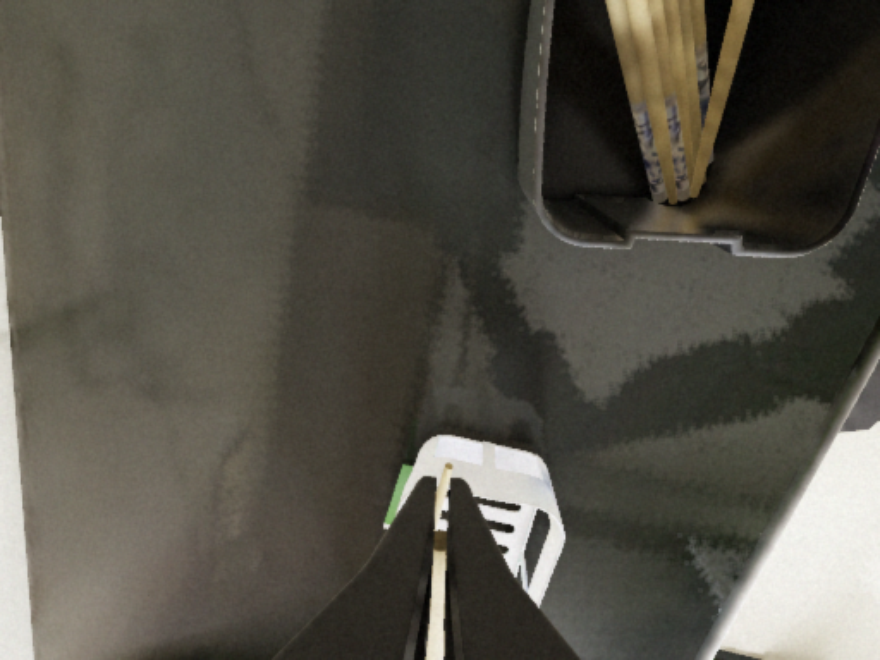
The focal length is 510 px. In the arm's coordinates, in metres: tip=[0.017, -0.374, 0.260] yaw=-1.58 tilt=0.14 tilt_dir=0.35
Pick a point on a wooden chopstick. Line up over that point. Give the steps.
Wooden chopstick: at (726, 67)
Spot straight below the gripper: (470, 270)
Gap right in the picture ≈ 0.103 m
Gap up in the picture ≈ 0.105 m
Picture right, in the arm's axes = (cos(yaw), sin(yaw)) = (cos(-1.58), sin(-1.58)) = (-0.009, -1.000)
Picture up, in the arm's axes = (-sin(yaw), cos(yaw)) = (1.000, -0.009)
Move = gap right × picture right + gap up × picture up = 0.103 × (-0.009, -1.000) + 0.105 × (1.000, -0.009) = (0.104, -0.104) m
Target = tip + move = (0.017, -0.374) + (0.104, -0.104) = (0.121, -0.478) m
Length of the move = √(0.104² + (-0.104)²) = 0.147 m
Lined up before the move (within 0.02 m)? 0.147 ≥ 0.02, so no
